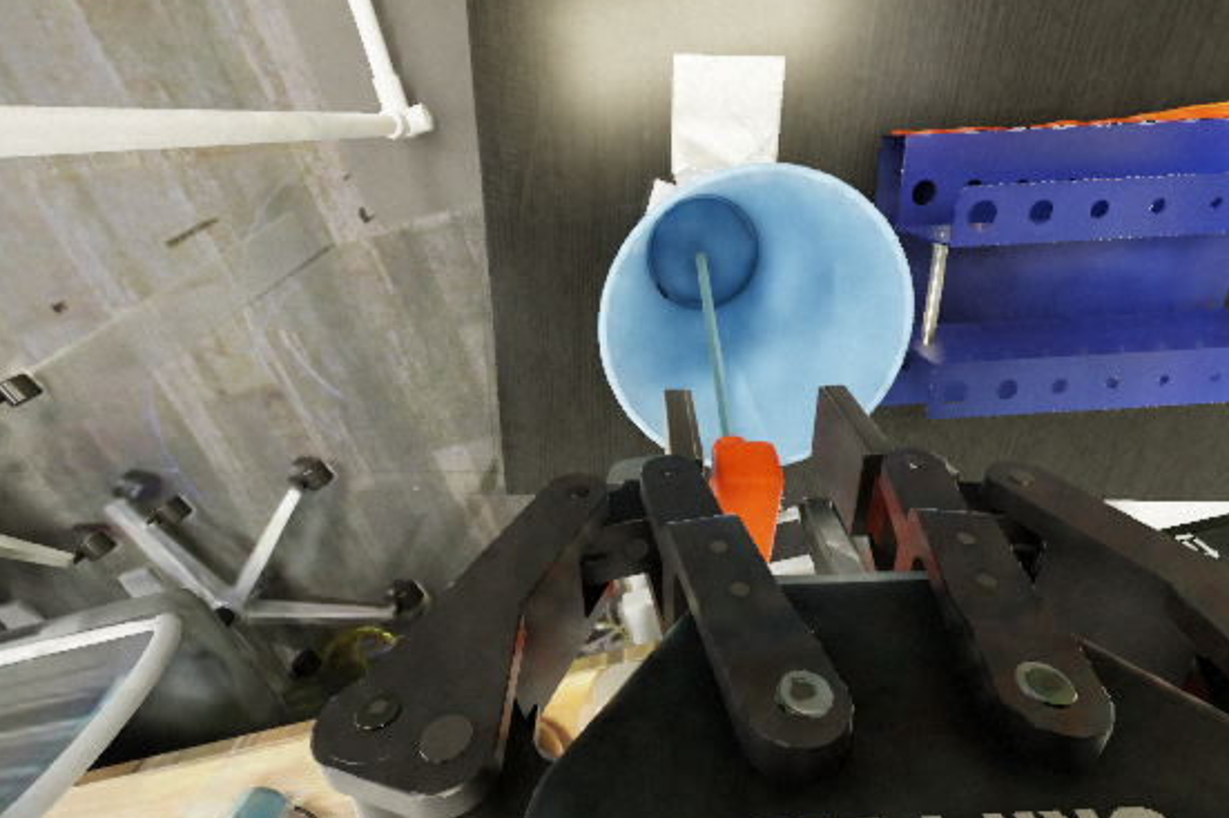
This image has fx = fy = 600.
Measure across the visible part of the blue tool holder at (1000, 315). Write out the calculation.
Physical size ≈ 12.6 cm
Opposite edges: (1168, 111), (1185, 402)
Size in pixels = √((1185 − 1168)² + (402 − 111)²) = 291 px
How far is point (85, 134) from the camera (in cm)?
48.4
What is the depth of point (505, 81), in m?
0.260
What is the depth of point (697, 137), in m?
0.271
